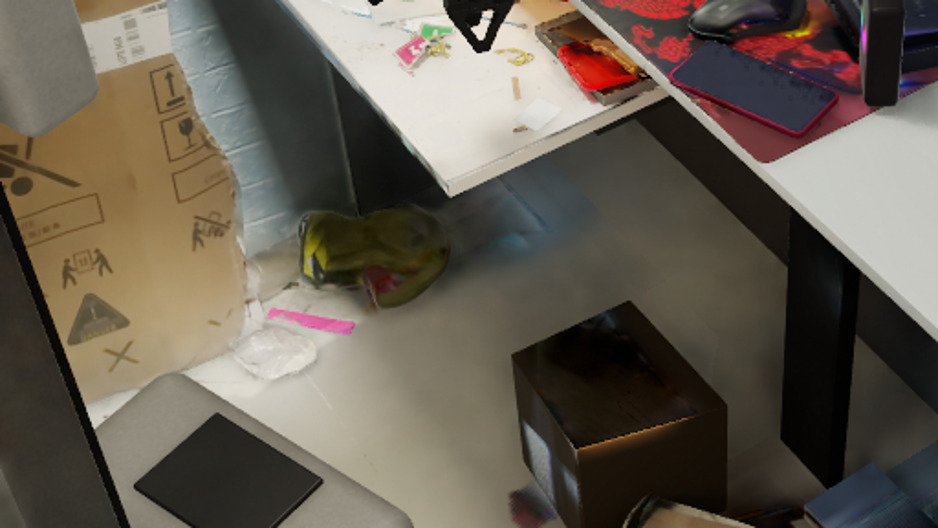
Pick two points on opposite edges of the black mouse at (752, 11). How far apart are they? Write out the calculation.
Physical size ≈ 12.3 cm
Opposite edges: (689, 22), (807, 2)
Apparent size = √((807 − 689)² + (22 − 2)²) = 120 px
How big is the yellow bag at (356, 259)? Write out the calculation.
Physical size ≈ 23.9 cm
Opposite edges: (298, 266), (450, 250)
Apparent size = √((450 − 298)² + (266 − 250)²) = 153 px
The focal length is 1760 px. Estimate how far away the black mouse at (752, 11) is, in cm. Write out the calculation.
Depth = focal length × physical size ÷ apparent size = 1760 × 12.3 ÷ 120 = 180.4 cm
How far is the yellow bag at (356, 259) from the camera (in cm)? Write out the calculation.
Depth = focal length × physical size ÷ apparent size = 1760 × 23.9 ÷ 153 = 274.9 cm
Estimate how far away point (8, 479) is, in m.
1.870
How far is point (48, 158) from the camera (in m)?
2.409
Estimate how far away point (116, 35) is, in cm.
236.6
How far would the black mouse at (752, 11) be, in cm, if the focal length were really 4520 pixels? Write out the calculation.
Depth = focal length × physical size ÷ apparent size = 4520 × 12.3 ÷ 120 = 463.3 cm
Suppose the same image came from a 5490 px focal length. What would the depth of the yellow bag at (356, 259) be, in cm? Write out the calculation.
Depth = focal length × physical size ÷ apparent size = 5490 × 23.9 ÷ 153 = 857.6 cm
